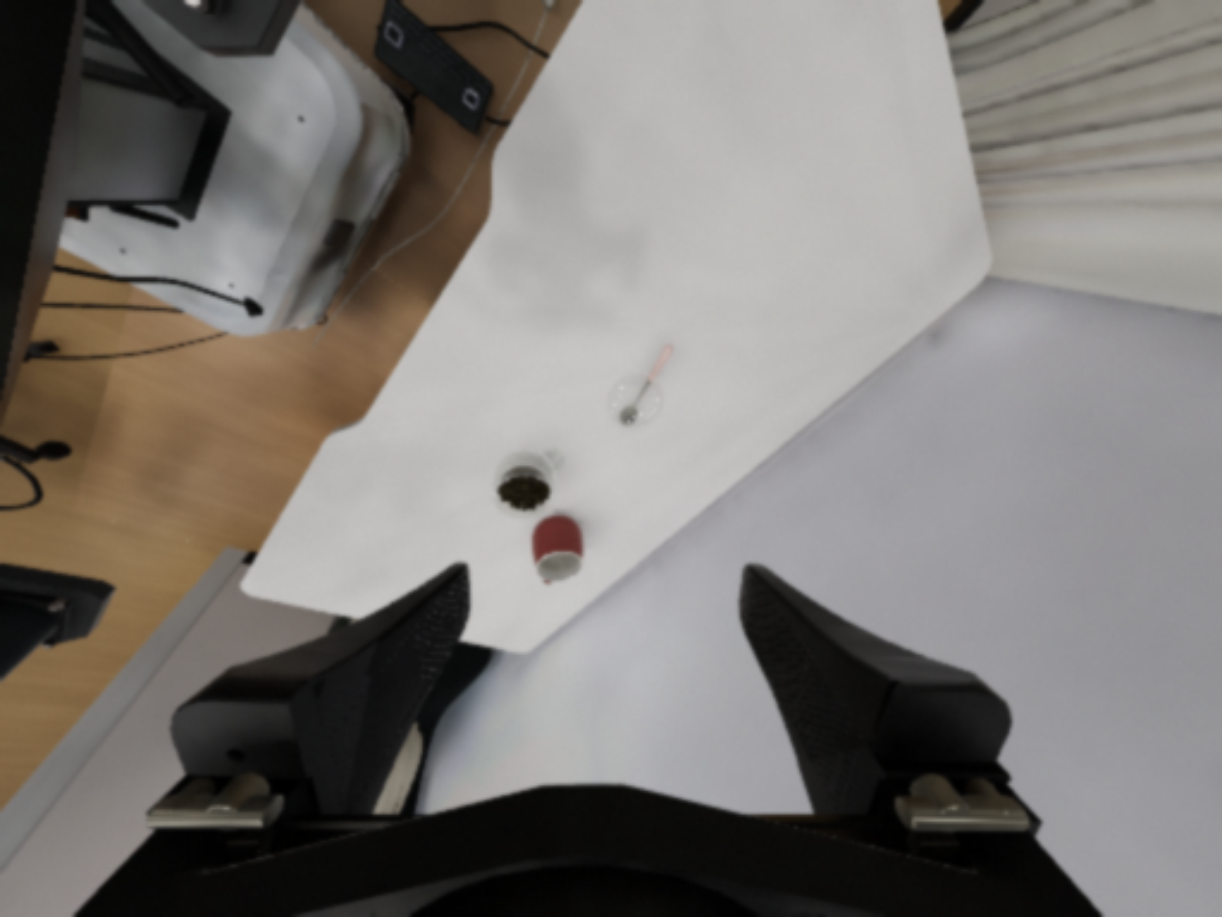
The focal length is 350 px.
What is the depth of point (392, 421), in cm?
49.4
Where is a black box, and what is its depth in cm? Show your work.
Pixel: (397, 51)
Edge pixels: (415, 89), (451, 47)
Size in the image = sqrt((451 - 415)^2 + (89 - 47)^2) = 55 px
Physical size ≈ 11.0 cm
Depth = focal length * physical size / size in the image = 350 * 11.0 / 55 = 70.0 cm
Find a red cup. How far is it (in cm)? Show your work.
Pixel: (562, 548)
Edge pixels: (558, 515), (558, 582)
Size in the image = 582 - 515 = 67 px
Physical size ≈ 12.0 cm
Depth = focal length * physical size / size in the image = 350 * 12.0 / 67 = 62.7 cm
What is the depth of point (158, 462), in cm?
119.2
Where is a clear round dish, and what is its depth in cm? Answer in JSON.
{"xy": [652, 409], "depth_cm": 55.9}
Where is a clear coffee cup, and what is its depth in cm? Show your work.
Pixel: (545, 469)
Edge pixels: (527, 448), (527, 519)
Size in the image = 519 - 448 = 71 px
Physical size ≈ 11.1 cm
Depth = focal length * physical size / size in the image = 350 * 11.1 / 71 = 54.7 cm
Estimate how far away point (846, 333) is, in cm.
54.9
